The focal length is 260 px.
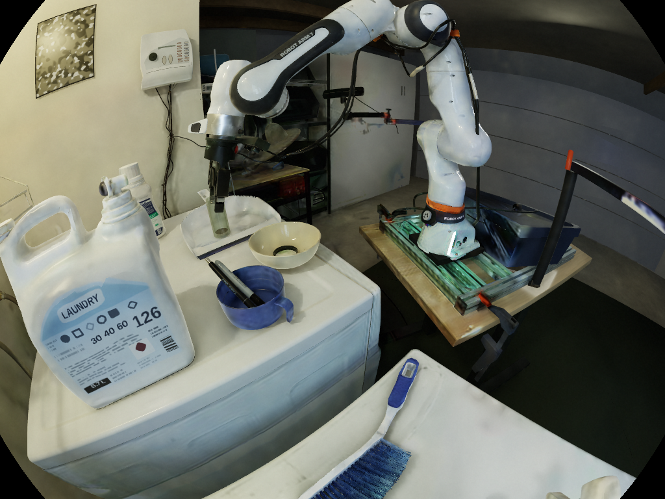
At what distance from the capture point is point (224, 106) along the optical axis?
46.4 centimetres

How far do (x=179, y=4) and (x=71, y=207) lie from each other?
36.09 inches

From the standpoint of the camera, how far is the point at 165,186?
0.77 m

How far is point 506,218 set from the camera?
649mm

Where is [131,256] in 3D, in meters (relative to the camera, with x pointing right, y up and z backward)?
(-0.222, -0.008, -0.231)

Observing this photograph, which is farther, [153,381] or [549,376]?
[549,376]

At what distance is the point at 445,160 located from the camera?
0.66 metres

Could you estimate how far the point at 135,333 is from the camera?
0.23 meters

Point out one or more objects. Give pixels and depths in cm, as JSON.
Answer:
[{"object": "large white detergent jug", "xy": [71, 292], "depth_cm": 17.4}, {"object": "cream bowl", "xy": [269, 236], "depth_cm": 55.5}]

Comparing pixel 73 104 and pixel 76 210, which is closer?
pixel 76 210

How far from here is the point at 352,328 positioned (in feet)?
1.42

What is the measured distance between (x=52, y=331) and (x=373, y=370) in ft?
2.04

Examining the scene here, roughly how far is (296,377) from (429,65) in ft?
2.39

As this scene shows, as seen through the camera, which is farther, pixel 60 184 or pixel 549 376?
pixel 549 376

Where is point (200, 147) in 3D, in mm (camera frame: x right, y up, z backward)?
(-489, 379, -836)

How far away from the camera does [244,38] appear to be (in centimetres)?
124.8

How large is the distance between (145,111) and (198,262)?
0.61 m

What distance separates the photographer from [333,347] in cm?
41.7
